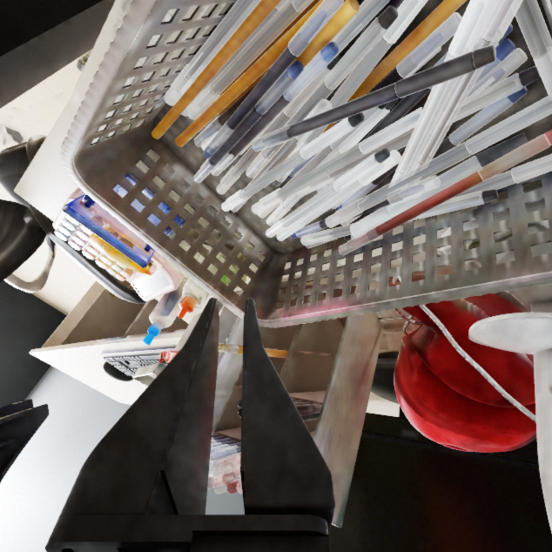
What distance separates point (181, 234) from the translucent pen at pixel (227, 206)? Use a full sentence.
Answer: The distance of point (181, 234) from the translucent pen at pixel (227, 206) is about 0.047 m.
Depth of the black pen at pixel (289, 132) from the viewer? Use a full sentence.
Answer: Looking through the camera, the black pen at pixel (289, 132) is about 0.213 m away.
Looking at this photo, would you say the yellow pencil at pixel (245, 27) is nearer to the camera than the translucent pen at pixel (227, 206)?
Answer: Yes
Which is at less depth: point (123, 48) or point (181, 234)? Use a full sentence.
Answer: Comparing how far point (123, 48) and point (181, 234) are from the camera, the nearer is point (123, 48).
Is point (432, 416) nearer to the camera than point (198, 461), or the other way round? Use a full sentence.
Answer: Comparing how far point (198, 461) and point (432, 416) are from the camera, the nearer is point (198, 461).
